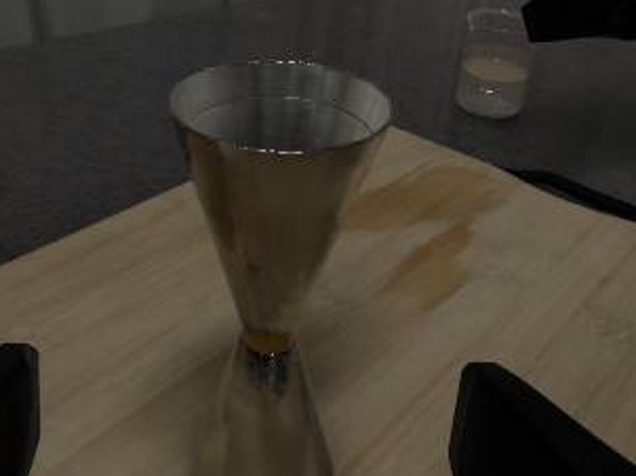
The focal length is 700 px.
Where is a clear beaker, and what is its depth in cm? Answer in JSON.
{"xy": [487, 70], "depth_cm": 44.6}
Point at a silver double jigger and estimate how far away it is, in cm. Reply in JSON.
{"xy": [262, 175], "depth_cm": 13.1}
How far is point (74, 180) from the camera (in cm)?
37.5
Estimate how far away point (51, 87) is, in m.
0.482
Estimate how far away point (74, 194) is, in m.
0.363
